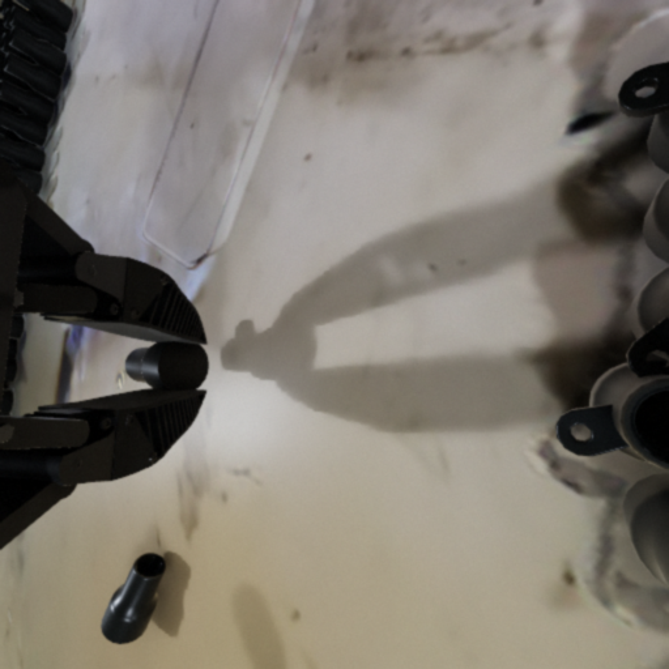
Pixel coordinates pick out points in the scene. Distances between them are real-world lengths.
**Question:** Please estimate how far point column 105, row 474 lies from point column 642, row 497. Tell me briefly.
**Answer:** That's roughly 5.9 inches.

**Question:** Estimate the distance that separates the black stepped cylinder at column 191, row 373 and point column 60, row 433. Tell me briefly.
**Answer:** They're about 3.2 inches apart.

**Question:** How far from the camera would you say point column 60, row 433 is? Tell me briefly.
**Answer:** Somewhere near 3.7 inches.

**Question:** Report the depth value at the black stepped cylinder at column 191, row 373. Tell me briefly.
**Answer:** 6.9 inches from the camera.

**Question:** What's the distance from my viewpoint to point column 64, row 22? Tell me briefly.
**Answer:** Close to 14.7 inches.

**Question:** What is the distance between the camera and point column 4, row 254? Tell me briefly.
**Answer:** The camera is 2.7 inches from point column 4, row 254.

**Question:** Need depth of point column 105, row 474 from the camera. Tell me briefly.
**Answer:** Looks like 4.4 inches.

